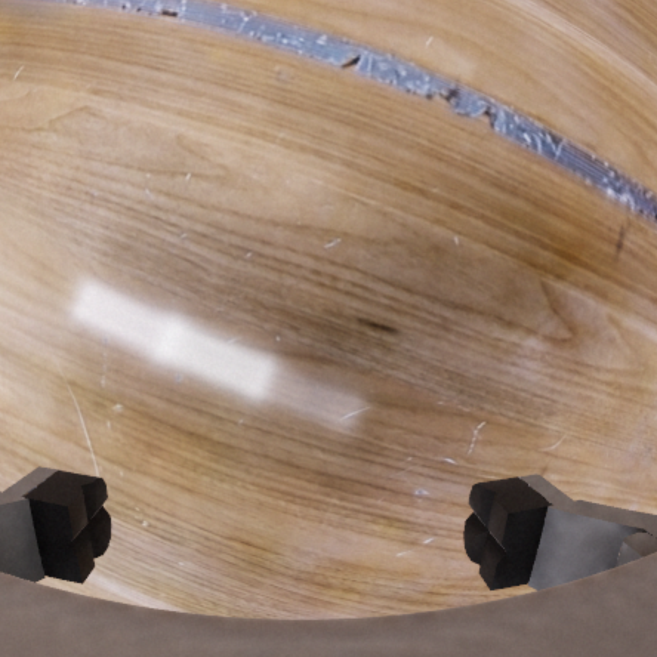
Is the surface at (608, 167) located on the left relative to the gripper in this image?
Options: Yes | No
No
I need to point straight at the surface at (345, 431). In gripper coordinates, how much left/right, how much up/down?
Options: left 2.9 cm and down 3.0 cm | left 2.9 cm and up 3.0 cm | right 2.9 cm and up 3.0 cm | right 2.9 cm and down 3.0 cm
right 2.9 cm and down 3.0 cm
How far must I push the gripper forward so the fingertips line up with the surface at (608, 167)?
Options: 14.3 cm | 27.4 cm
14.3 cm
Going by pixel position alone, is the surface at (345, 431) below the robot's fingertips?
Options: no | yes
no
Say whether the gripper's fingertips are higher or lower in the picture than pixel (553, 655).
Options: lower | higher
higher
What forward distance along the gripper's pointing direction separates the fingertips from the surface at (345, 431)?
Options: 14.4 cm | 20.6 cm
14.4 cm
